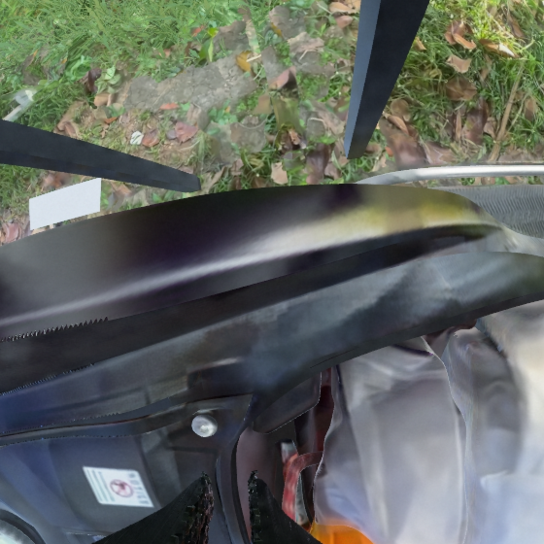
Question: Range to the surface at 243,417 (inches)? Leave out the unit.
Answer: 5

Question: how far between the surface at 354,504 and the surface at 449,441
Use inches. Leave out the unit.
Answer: 3

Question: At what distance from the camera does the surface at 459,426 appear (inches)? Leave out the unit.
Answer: 6

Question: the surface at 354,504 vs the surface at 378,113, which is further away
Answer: surface at 378,113

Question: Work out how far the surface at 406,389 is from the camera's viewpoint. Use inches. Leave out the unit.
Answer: 7

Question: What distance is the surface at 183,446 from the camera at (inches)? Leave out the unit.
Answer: 5

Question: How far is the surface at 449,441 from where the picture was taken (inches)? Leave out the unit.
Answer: 6

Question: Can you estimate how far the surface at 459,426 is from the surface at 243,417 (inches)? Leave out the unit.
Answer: 5

